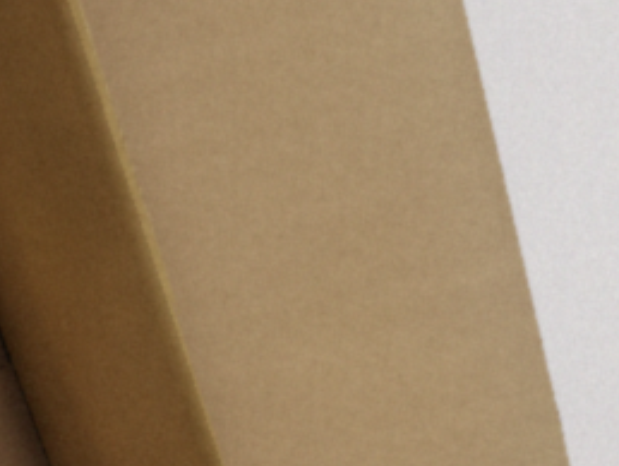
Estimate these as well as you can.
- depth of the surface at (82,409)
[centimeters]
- 32.1 centimetres
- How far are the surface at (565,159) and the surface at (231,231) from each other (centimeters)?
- 22.8 centimetres
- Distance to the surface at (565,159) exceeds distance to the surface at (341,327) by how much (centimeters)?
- 19.8 centimetres
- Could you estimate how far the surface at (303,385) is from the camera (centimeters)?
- 26.5 centimetres
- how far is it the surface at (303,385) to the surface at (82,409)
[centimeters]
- 7.7 centimetres
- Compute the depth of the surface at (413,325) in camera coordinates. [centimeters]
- 25.9 centimetres
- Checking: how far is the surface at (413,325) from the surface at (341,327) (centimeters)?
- 1.4 centimetres
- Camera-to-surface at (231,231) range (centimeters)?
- 25.6 centimetres
